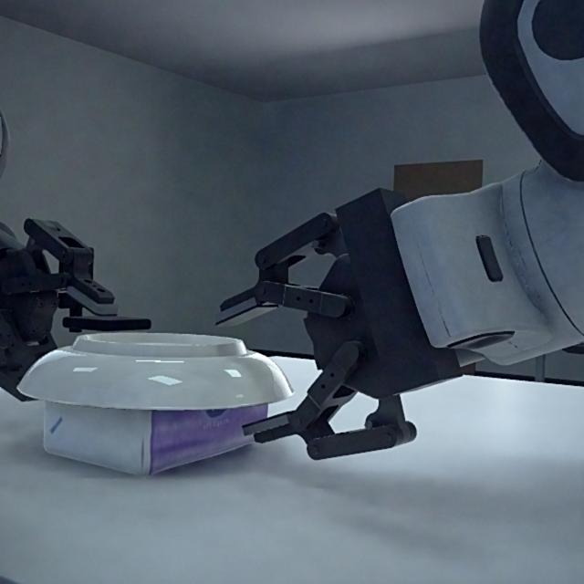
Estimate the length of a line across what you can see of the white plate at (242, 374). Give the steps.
Physical size ≈ 16.1 cm
Edges: (27, 371), (282, 371)
Apparent size = 282 - 27 = 255 px
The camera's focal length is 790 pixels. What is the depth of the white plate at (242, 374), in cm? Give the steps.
Depth = focal length * physical size / apparent size = 790 * 16.1 / 255 = 49.9 cm
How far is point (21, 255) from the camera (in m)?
0.62
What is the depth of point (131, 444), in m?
0.47
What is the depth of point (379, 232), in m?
0.36
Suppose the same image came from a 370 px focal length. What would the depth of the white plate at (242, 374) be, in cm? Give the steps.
Depth = focal length * physical size / apparent size = 370 * 16.1 / 255 = 23.4 cm
